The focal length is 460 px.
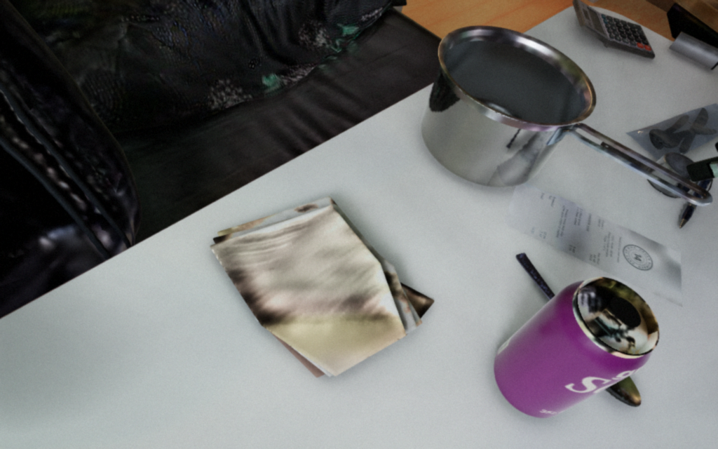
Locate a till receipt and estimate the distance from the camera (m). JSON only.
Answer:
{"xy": [578, 223], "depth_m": 0.509}

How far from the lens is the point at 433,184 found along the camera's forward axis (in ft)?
1.664

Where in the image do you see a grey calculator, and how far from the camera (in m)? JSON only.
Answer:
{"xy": [628, 41], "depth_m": 0.791}

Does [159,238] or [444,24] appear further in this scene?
[444,24]

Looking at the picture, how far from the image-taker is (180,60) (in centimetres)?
72.3

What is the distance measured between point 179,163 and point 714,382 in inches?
28.76

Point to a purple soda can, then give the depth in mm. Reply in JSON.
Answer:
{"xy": [615, 322], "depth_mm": 288}

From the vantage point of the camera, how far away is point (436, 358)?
14.99 inches

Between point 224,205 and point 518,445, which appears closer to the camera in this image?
point 518,445

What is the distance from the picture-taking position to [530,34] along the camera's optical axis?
2.531 ft

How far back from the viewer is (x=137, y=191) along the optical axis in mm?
517

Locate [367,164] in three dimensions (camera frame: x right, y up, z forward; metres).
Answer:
(0.010, 0.067, 0.507)

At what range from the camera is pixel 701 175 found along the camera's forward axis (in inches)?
20.44

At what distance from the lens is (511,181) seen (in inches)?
19.90

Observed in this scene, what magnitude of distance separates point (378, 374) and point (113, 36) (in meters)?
0.614

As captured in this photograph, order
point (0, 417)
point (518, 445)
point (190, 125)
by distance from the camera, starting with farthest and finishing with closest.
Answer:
point (190, 125) > point (518, 445) > point (0, 417)

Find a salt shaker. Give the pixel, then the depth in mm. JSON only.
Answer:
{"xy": [694, 50], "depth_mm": 805}

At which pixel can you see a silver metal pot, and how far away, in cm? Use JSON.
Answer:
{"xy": [476, 119], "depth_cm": 45.3}

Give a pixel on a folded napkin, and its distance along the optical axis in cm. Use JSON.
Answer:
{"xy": [320, 298], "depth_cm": 37.5}

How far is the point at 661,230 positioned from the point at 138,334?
21.89 inches

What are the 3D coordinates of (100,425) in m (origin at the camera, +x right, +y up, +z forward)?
(-0.173, -0.135, 0.307)

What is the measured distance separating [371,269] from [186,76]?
0.528 metres

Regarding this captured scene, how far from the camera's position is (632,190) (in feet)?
1.856
